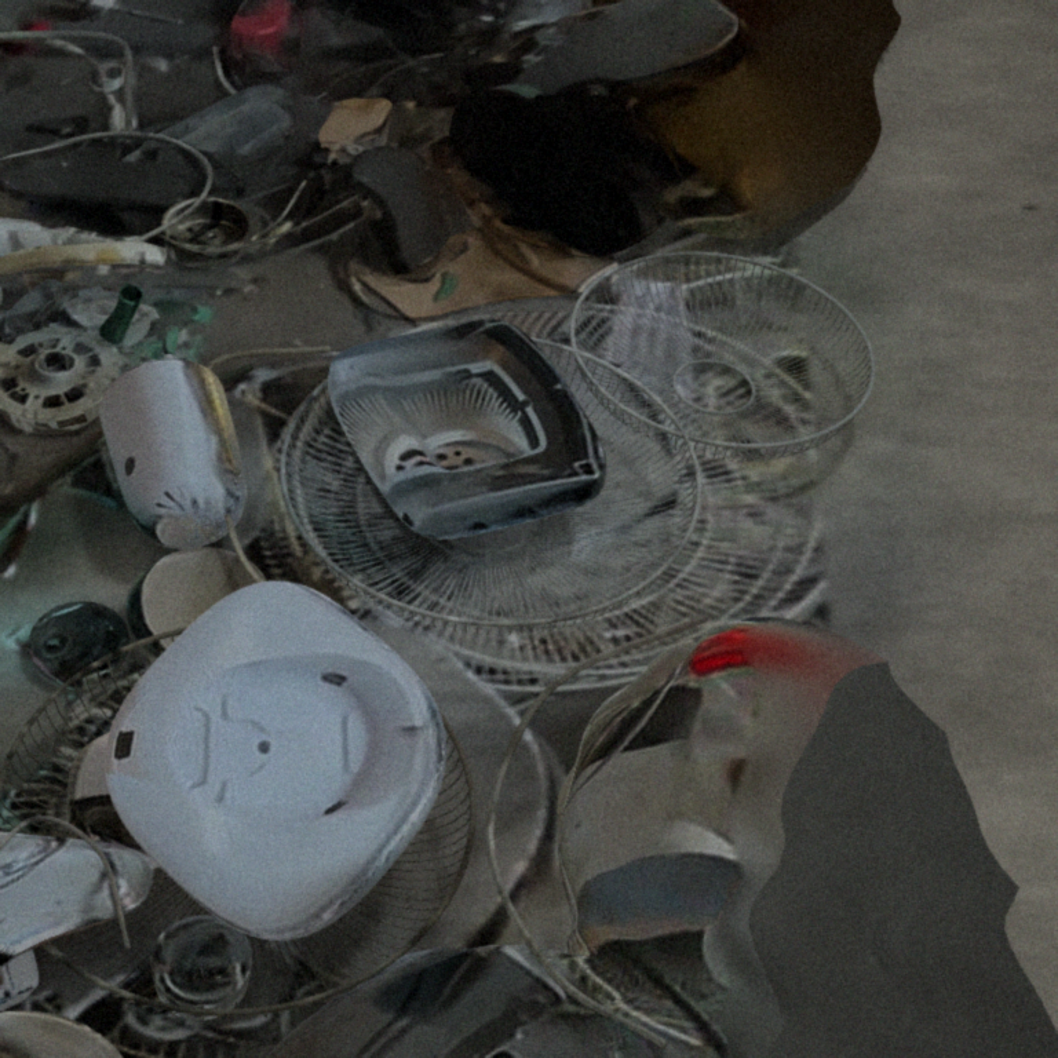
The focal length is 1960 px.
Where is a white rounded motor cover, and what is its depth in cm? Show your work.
Position in the image: (189, 408)
Opposite edges: (114, 470), (236, 438)
Size in pixels = √((236 − 114)² + (470 − 438)²) = 126 px
Physical size ≈ 10.1 cm
Distance = focal length × physical size ÷ size in pixels = 1960 × 10.1 ÷ 126 = 157.1 cm
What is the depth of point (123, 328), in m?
1.72
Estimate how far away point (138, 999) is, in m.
1.25
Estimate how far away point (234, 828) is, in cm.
127.2
